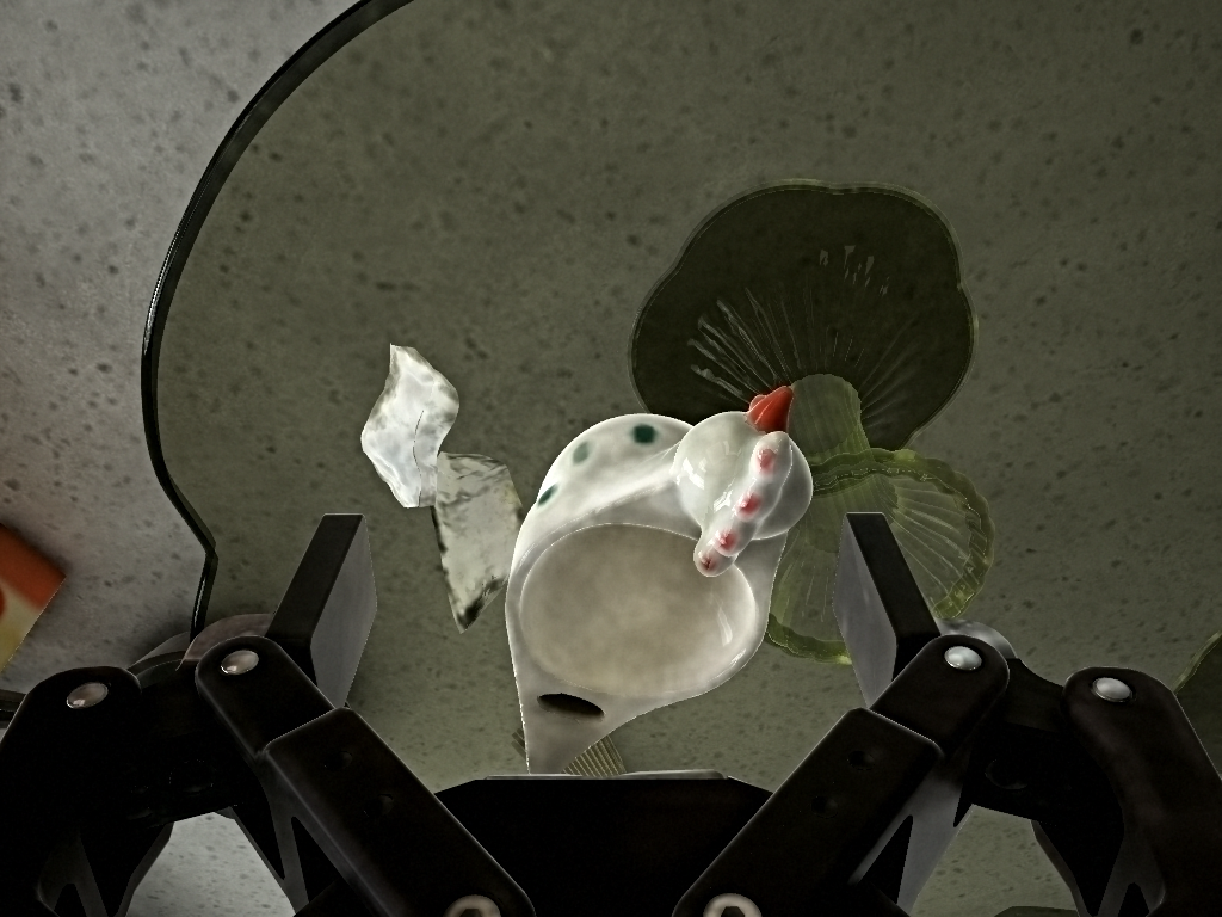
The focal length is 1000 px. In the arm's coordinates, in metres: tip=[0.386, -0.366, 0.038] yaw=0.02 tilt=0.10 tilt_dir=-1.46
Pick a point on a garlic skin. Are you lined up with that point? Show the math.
Garlic skin: at (474, 494)
Spot straight below the gripper: (599, 481)
Offset right in the picture ≈ -0.026 m
Offset up in the picture ≈ 0.000 m
Picture right, in the arm's axes = (cos(yaw), sin(yaw)) = (cos(0.02), sin(0.02)) = (1.000, 0.020)
Picture up, in the arm's axes = (-sin(yaw), cos(yaw)) = (-0.020, 1.000)
Move = offset right · picture right + offset up · picture up = -0.026 · (1.000, 0.020) + 0.000 · (-0.020, 1.000) = (-0.026, -0.001) m
New position = tip + move = (0.386, -0.366) + (-0.026, -0.001) = (0.360, -0.367) m
Length of the move = √((-0.026)² + (-0.001)²) = 0.026 m
Lined up (within 0.02 m)? 0.026 ≥ 0.02, so no
